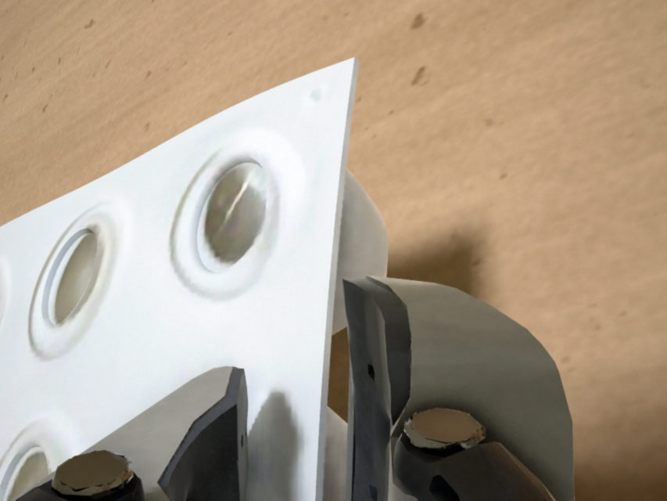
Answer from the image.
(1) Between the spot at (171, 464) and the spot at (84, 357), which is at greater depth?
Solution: spot at (84, 357)
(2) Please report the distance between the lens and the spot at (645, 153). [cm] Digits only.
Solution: 19.0
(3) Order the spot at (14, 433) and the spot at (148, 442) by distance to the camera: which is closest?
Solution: spot at (148, 442)
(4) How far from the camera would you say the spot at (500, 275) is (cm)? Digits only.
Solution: 20.7
